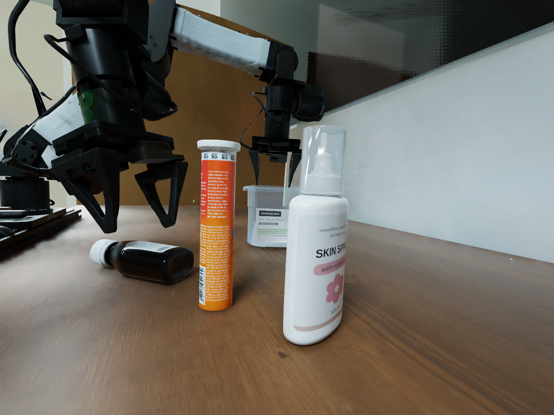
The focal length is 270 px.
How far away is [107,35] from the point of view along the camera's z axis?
0.278m

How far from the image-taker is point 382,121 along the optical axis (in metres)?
0.727

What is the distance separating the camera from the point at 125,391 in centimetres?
13.3

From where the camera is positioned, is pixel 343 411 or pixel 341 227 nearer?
pixel 343 411

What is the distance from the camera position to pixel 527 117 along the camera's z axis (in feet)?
1.461

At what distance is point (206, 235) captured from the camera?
211 millimetres

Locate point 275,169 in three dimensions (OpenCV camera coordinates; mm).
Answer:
(-5, -178, 1240)

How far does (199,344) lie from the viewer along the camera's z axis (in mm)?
172

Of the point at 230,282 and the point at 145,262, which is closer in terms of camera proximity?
the point at 230,282

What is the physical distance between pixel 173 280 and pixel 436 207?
0.562 m

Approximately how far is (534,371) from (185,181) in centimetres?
108.3

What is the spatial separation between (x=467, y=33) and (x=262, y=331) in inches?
28.44

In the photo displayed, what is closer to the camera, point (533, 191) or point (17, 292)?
point (17, 292)

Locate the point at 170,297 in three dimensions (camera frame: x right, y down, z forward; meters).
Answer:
(-0.096, 0.081, 0.240)

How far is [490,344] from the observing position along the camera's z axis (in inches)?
7.33

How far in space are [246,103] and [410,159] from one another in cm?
74.5

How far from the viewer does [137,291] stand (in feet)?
0.816
